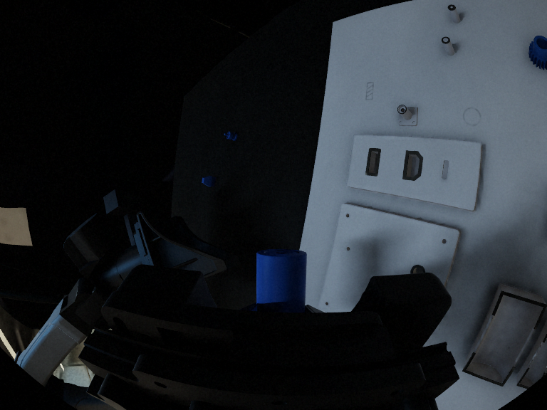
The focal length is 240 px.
How much farther away does the spot at 262,198 sit than the spot at 494,171, in cm? No need to be exact. Answer: 22 cm
Distance from camera to the spot at 449,46: does it exceed 5.5 cm? Answer: yes
how far away is the spot at 296,100 from the spot at 523,268
I need it in cm. No need to be exact. Answer: 30 cm
From the camera, how far is the spot at 523,268, in cm? No need to be exact. Answer: 10 cm
Which one is closer to the lens, the spot at 469,217 or the spot at 296,100, in this image? Answer: the spot at 469,217
So how far away from us is the spot at 275,92 in this picture, in cm? No need to be exact. Answer: 32 cm
